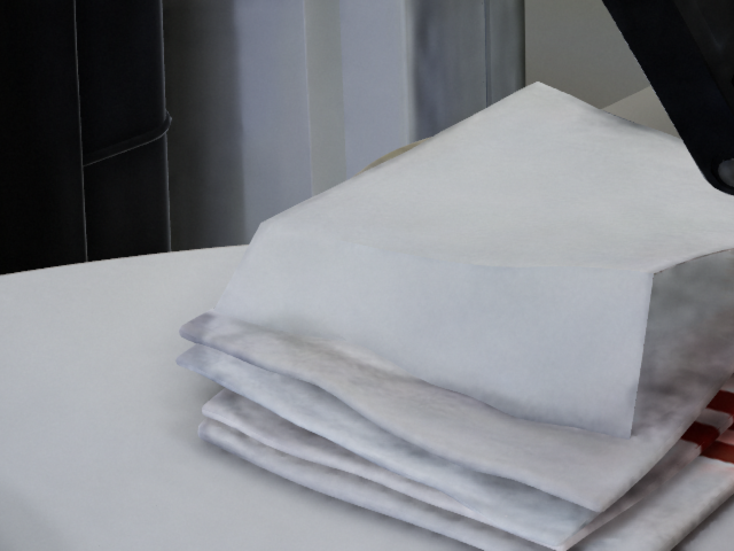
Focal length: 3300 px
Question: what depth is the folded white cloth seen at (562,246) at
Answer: approx. 0.891 m

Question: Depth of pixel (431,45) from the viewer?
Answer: approx. 1.384 m

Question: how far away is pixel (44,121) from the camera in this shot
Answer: approx. 1.330 m

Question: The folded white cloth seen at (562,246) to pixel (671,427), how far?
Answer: approx. 0.062 m

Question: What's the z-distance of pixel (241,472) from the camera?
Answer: approx. 0.888 m

